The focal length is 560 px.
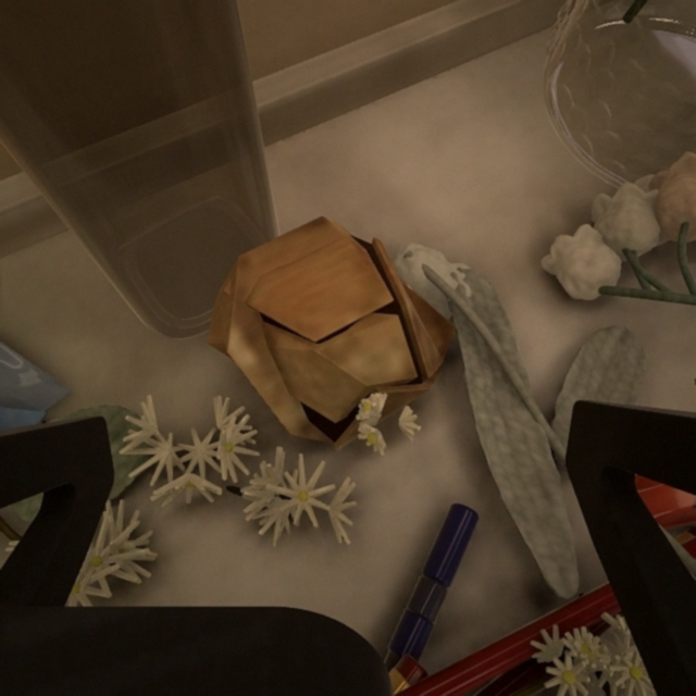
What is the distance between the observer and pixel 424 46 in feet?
0.751

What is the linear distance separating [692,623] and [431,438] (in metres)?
0.111

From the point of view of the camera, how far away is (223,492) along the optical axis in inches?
7.04

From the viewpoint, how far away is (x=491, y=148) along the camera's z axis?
0.233m

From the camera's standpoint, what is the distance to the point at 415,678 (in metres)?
0.144

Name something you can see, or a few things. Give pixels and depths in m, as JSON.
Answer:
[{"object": "white flower sprig", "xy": [150, 422], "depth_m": 0.163}, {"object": "brown faceted ball", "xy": [308, 350], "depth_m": 0.143}, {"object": "blue pen", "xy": [414, 632], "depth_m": 0.154}, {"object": "grey green leaf stem", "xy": [498, 413], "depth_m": 0.172}, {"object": "bell flower stem", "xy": [647, 216], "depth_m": 0.190}]

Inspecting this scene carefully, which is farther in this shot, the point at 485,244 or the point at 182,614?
the point at 485,244

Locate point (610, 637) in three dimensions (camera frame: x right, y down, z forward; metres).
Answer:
(0.078, 0.086, 0.165)

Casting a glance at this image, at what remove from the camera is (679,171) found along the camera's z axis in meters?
0.192

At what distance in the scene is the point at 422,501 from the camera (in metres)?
0.179

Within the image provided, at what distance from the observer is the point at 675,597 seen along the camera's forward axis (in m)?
0.080

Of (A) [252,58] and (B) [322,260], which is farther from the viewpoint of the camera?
(A) [252,58]

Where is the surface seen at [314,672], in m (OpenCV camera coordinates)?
(-0.001, 0.014, 0.024)

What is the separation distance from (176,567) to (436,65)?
8.75 inches

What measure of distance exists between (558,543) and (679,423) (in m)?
0.097

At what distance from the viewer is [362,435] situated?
0.141 m

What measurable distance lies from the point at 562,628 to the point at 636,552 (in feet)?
0.249

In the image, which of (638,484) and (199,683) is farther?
(638,484)
